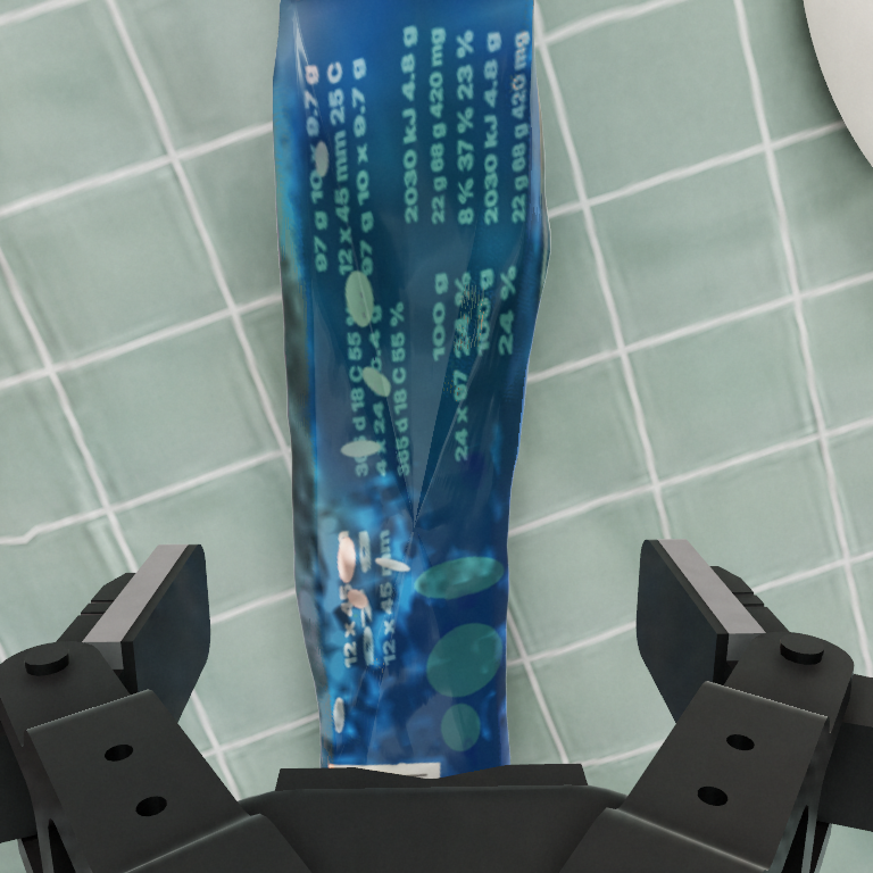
How should I move, left or right, to get my gripper in line with the point at (113, 554)?
(A) left (B) right
Answer:
(A) left
How long is a straight line from the fingertips to the point at (26, 499)?
(A) 5 inches (B) 10 inches
Answer:
(A) 5 inches
In the photo, does the point at (25, 41) appear to the left of the hand?
(A) Yes (B) No
Answer:
(A) Yes
How far ahead of your fingertips is the point at (25, 41), counting only the way the gripper faces?
(A) 3 inches (B) 6 inches
Answer:
(A) 3 inches
My hand camera: how far up or down to the point at (25, 41) from my aim?
(A) down: 4 inches (B) up: 4 inches
Answer:
(B) up: 4 inches
Teleop check — nudging the hand 2 inches forward, would it still be short of the point at (113, 554)?
(A) No (B) Yes
Answer:
(B) Yes
